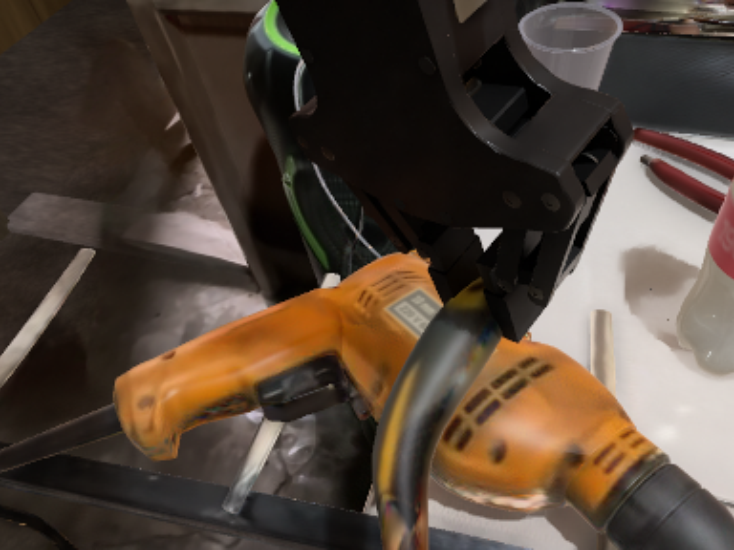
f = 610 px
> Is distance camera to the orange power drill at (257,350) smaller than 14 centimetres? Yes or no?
no
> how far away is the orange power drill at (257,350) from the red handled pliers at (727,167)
33.0 centimetres
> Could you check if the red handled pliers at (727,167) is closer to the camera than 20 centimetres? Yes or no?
no
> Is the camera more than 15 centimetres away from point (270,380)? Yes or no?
yes
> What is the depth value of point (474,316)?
17.6 centimetres
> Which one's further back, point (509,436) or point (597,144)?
point (509,436)
